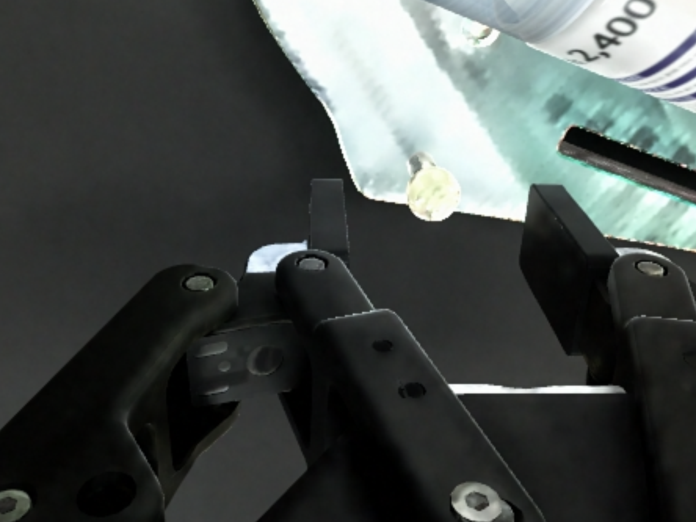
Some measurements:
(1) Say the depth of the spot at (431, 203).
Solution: 19.1 cm
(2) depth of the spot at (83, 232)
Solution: 24.0 cm
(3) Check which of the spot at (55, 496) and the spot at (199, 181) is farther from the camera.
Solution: the spot at (199, 181)
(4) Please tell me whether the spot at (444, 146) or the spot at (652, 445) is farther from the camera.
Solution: the spot at (444, 146)
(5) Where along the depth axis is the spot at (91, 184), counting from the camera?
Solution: 23.2 cm
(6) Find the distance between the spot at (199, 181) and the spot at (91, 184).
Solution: 3.4 cm
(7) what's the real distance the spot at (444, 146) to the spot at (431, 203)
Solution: 2.9 cm
